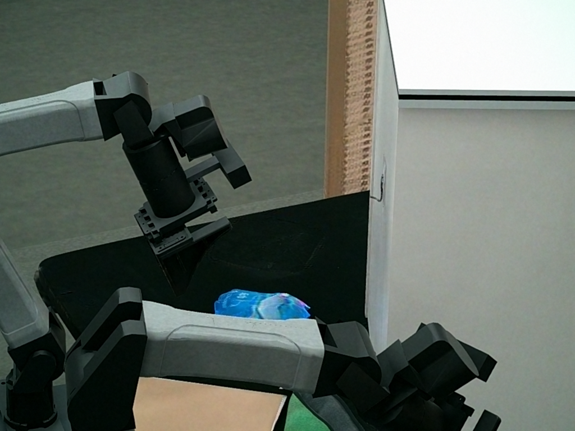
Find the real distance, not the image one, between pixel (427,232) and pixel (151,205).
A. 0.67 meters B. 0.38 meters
B. 0.38 meters
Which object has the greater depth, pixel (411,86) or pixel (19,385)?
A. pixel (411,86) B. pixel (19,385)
B. pixel (19,385)
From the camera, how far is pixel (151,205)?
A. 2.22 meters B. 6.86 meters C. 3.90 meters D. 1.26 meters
A. 2.22 meters
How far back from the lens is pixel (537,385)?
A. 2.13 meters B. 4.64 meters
A. 2.13 meters
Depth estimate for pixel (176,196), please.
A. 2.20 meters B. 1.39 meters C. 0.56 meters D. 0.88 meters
A. 2.20 meters
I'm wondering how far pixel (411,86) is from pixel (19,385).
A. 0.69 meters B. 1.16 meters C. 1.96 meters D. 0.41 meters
A. 0.69 meters
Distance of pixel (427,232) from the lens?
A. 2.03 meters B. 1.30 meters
A. 2.03 meters
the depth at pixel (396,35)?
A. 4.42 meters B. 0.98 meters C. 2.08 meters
C. 2.08 meters
